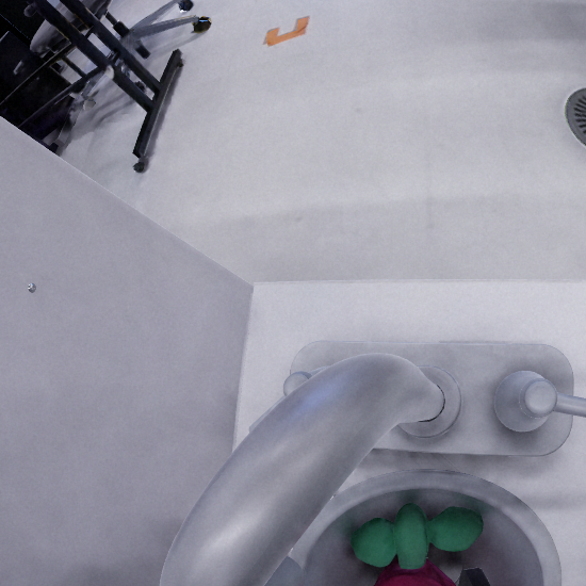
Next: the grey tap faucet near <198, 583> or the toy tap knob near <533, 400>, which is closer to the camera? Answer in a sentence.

Between the grey tap faucet near <198, 583> and the toy tap knob near <533, 400>, the one that comes first in depth is the grey tap faucet.

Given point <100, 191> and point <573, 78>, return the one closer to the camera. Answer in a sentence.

Between point <100, 191> and point <573, 78>, the one closer to the camera is point <100, 191>.

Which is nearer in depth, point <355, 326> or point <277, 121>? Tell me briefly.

Depth-wise, of point <355, 326> and point <277, 121>, the nearer is point <355, 326>.

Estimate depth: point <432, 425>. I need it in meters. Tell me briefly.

The camera sees point <432, 425> at a depth of 0.169 m.

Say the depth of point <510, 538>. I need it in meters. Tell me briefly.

Measured from the camera, point <510, 538> is 0.175 m away.

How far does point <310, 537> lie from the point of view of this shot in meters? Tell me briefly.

Along the camera's viewing axis, point <310, 537> is 0.196 m out.

